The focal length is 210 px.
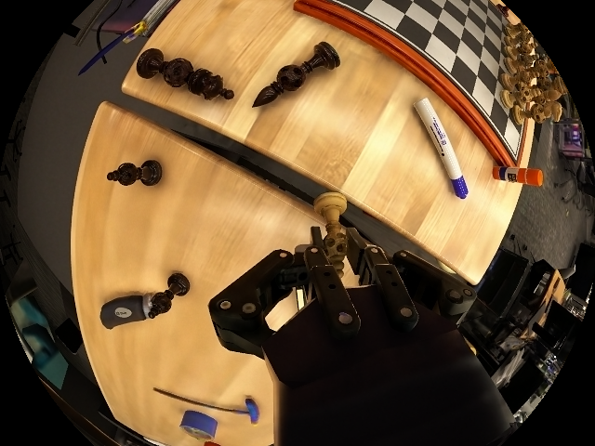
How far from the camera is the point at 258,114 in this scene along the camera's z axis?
0.583ft

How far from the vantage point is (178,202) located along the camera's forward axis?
0.632 ft

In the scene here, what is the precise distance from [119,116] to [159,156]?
0.094 m

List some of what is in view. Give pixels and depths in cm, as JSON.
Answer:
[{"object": "white marker", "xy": [429, 116], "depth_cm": 16.4}, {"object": "orange glue stick", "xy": [497, 175], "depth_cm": 18.4}]

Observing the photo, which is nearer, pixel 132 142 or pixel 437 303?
pixel 437 303

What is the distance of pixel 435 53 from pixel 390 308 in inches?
10.39

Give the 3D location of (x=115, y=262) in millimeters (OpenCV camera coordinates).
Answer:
(-253, 55, 208)

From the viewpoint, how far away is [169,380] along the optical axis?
10.59 inches

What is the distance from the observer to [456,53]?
0.453 feet

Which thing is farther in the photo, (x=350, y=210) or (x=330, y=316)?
(x=350, y=210)

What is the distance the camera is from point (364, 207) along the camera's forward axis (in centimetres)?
20.3

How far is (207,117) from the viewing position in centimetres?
17.6

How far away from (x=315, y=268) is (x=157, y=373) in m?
0.426

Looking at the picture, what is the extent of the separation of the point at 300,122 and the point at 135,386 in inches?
26.24

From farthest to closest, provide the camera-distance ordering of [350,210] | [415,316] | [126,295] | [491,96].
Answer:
[350,210], [126,295], [491,96], [415,316]

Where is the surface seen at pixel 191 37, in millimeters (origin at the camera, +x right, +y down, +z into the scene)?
(-121, -213, 149)

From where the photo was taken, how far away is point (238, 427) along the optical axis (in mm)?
320

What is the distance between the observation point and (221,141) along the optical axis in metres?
1.090
